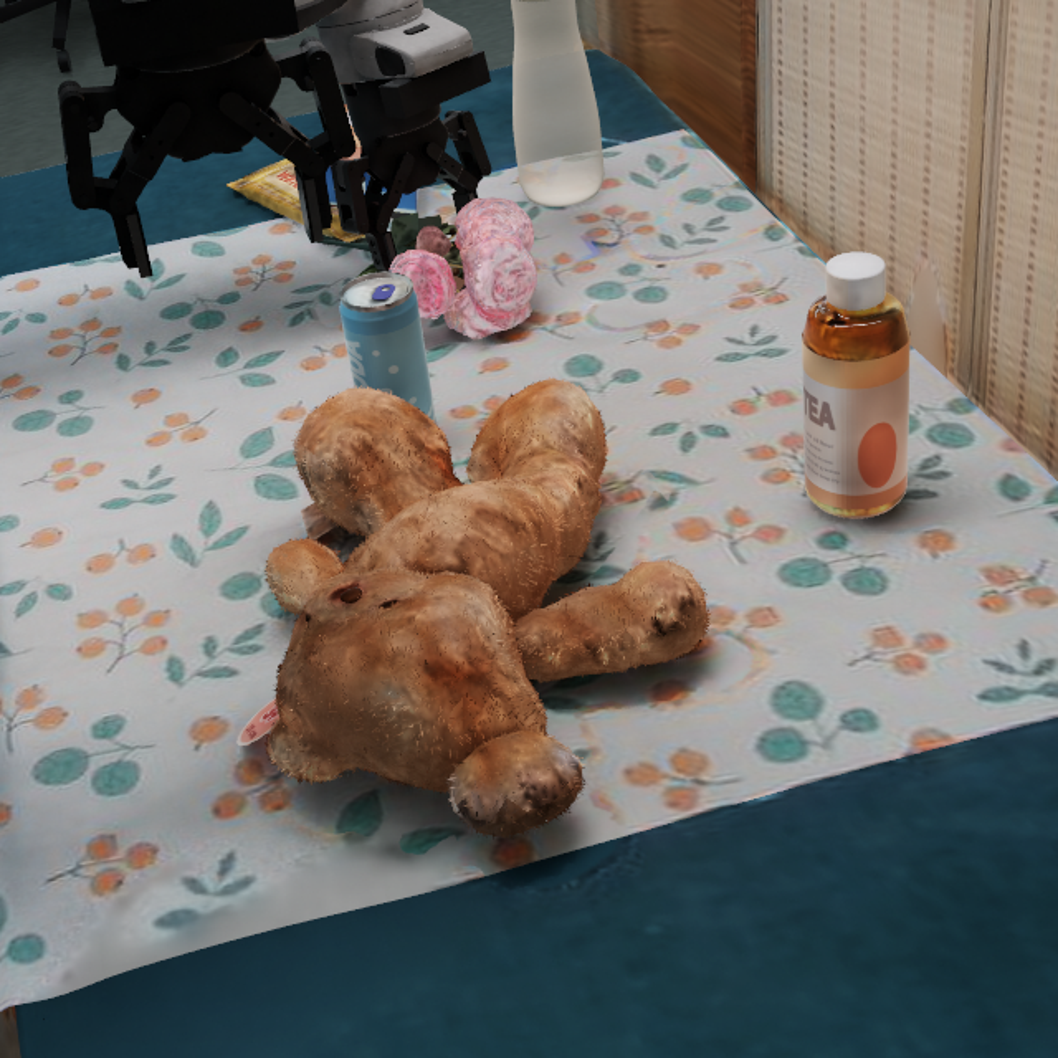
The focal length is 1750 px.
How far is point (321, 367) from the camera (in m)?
1.434
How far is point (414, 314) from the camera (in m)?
1.254
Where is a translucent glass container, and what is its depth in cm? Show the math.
Pixel: (564, 118)
Opposite edges: (512, 105), (595, 98)
Apparent size = sqrt((595 - 512)^2 + (105 - 98)^2) = 83 px
Real size ≈ 7.6 cm
Distance from the camera = focal length * real size / apparent size = 1750 * 7.6 / 83 = 160.2 cm
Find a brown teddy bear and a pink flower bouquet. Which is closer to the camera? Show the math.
Brown teddy bear: at (450, 589), depth ≈ 98.5 cm
Pink flower bouquet: at (511, 268), depth ≈ 141.8 cm
Compare the depths: 98.5 < 141.8
Closer: brown teddy bear
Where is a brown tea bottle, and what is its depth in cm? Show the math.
Pixel: (850, 438)
Opposite edges: (803, 405), (908, 405)
Apparent size = 908 - 803 = 105 px
Real size ≈ 6.8 cm
Distance from the camera = focal length * real size / apparent size = 1750 * 6.8 / 105 = 113.3 cm
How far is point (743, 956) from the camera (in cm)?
88.4
